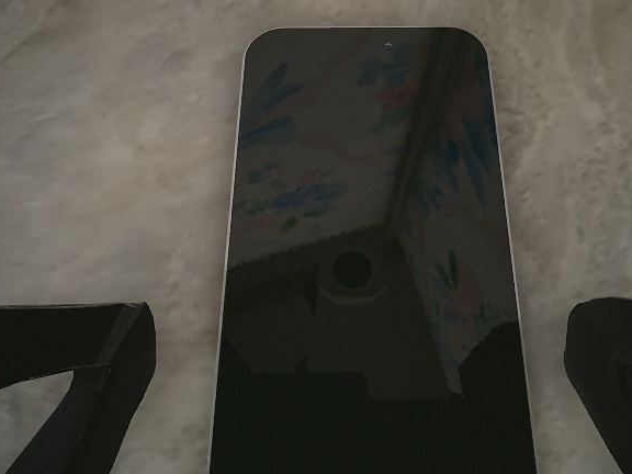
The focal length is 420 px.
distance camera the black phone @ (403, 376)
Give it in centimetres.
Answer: 9.6 cm
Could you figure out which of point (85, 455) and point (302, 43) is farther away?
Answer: point (302, 43)
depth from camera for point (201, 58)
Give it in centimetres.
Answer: 13.9 cm
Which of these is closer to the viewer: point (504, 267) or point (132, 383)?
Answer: point (132, 383)
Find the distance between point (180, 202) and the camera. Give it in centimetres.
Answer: 12.3 cm
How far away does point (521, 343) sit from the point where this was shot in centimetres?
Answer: 9.6 cm
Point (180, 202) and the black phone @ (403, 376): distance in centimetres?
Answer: 7.7 cm
